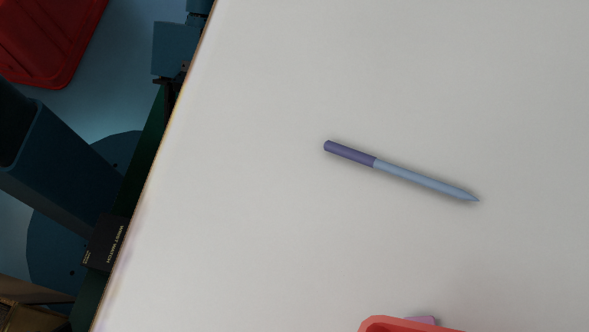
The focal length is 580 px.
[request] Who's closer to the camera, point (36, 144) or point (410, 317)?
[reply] Point (410, 317) is closer.
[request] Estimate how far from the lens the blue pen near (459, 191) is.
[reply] Close to 19.4 inches.
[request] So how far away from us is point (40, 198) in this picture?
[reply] Roughly 44.5 inches.
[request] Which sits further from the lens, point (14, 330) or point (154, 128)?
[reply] Point (154, 128) is further.
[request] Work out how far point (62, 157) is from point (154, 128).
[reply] Around 7.5 inches.
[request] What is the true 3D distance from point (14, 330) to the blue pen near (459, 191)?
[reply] Just about 29.9 inches.
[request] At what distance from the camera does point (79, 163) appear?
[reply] Roughly 46.1 inches from the viewpoint.
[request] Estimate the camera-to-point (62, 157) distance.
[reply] 43.9 inches or so.
